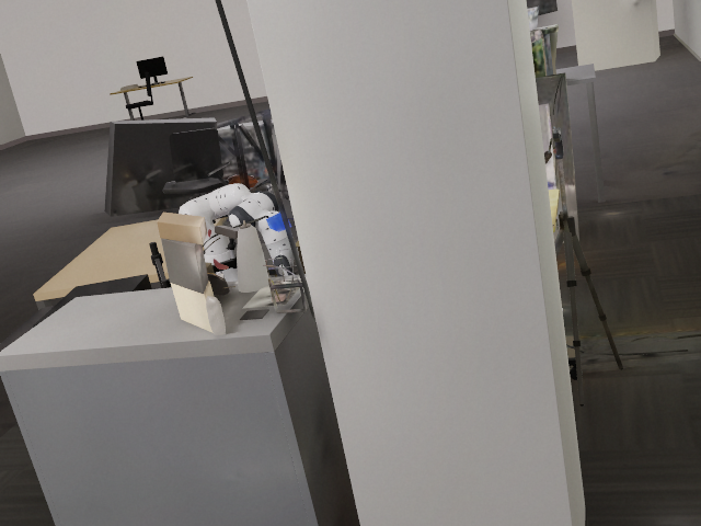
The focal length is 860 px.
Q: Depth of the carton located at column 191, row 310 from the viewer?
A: 8.1 feet
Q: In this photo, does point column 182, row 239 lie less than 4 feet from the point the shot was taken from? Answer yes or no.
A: No
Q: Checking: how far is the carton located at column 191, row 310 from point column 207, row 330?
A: 0.3 feet
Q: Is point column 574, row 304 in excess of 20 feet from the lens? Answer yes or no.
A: No
